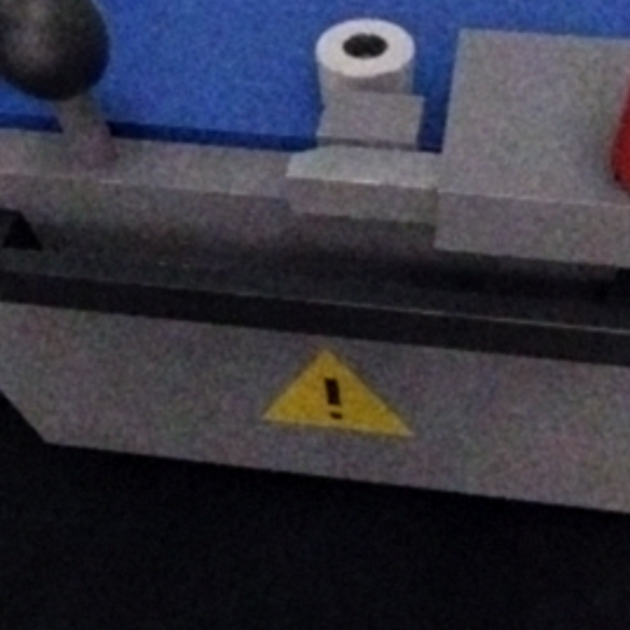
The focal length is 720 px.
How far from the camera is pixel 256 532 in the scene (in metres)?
0.271

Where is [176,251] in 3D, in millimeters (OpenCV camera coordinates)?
(-30, -13, 166)

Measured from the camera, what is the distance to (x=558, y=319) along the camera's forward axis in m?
0.134

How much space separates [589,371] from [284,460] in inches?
4.47

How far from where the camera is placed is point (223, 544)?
270 mm

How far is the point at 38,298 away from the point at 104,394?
0.074 m

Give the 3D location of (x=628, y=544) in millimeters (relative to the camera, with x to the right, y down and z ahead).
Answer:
(118, 86, 252)

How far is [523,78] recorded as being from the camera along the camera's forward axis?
0.443ft

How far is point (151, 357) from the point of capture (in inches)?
8.12

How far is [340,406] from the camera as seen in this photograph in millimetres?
208

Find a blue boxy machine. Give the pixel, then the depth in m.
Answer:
(596,282), 0.146 m

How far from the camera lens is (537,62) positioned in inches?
5.43

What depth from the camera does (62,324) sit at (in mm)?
201
